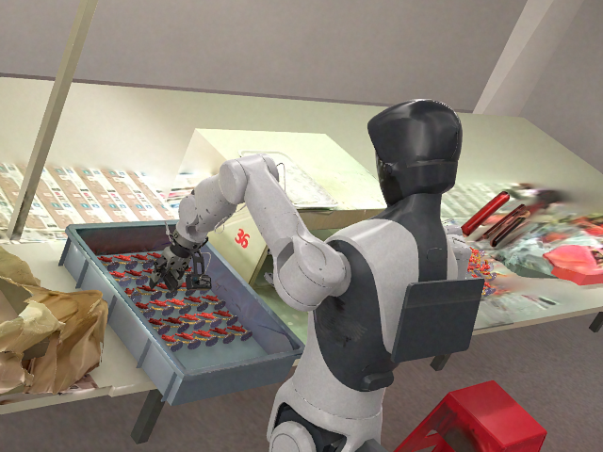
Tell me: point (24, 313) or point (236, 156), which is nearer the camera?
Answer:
point (24, 313)
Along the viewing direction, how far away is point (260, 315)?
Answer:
2.61 m
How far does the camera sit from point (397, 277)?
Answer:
2.00 m
